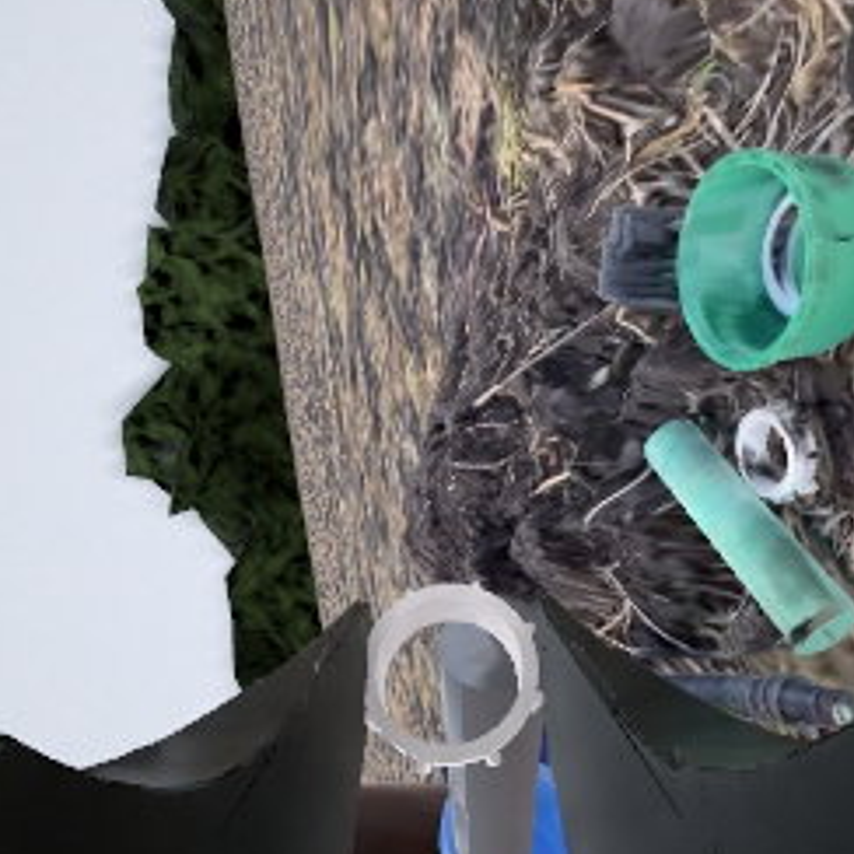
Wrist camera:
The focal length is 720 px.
* **width across the white grip ring at <495, 617>:** 3.2 cm
* **real distance the black threaded adaptor at <635, 257> to the green nut at <848, 253>:** 8.5 cm
